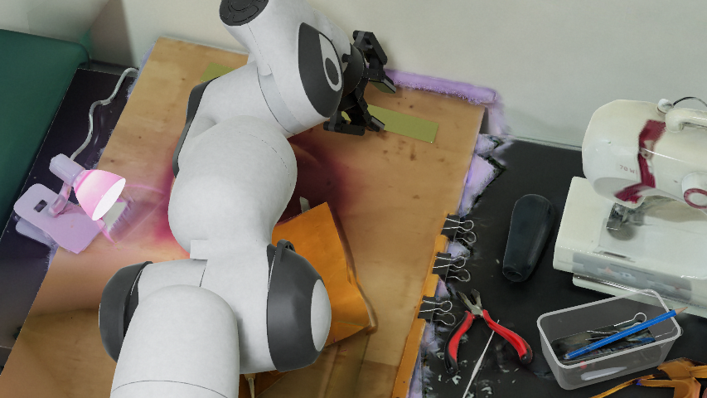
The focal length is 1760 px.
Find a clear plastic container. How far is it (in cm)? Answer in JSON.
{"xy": [577, 319], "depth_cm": 205.8}
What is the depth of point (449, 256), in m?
2.13
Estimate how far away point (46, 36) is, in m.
2.42
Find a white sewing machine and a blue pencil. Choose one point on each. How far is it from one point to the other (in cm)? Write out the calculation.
White sewing machine: at (658, 243), depth ≈ 209.2 cm
Blue pencil: at (630, 329), depth ≈ 203.8 cm
Difference in the image plane ≈ 10.3 cm
Depth difference = 209.2 − 203.8 = 5.4 cm
Straight-line distance = √(difference in the image plane² + depth difference²) = √(10.3² + 5.4²) = 11.6 cm
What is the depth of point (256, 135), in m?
1.74
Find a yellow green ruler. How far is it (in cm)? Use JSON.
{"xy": [394, 119], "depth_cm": 228.2}
